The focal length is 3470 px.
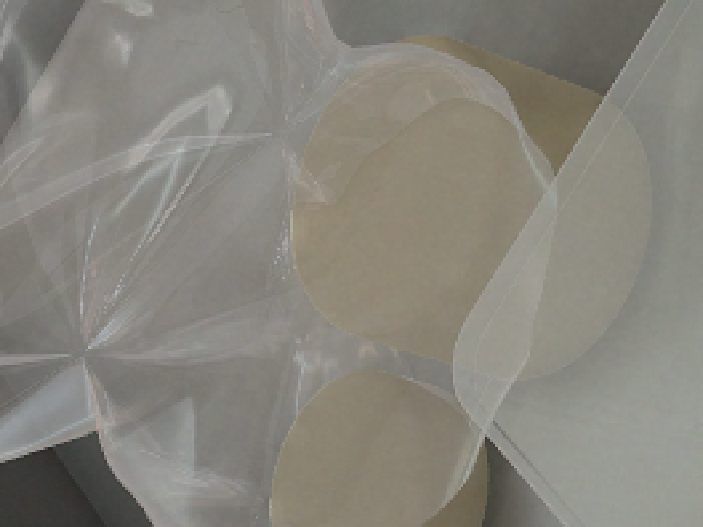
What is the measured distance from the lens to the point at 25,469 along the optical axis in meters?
1.01

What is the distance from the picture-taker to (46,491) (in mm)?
1007

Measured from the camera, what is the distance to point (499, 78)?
2.789 ft

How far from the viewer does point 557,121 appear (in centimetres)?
85.6

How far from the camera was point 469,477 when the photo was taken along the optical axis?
88.6 cm
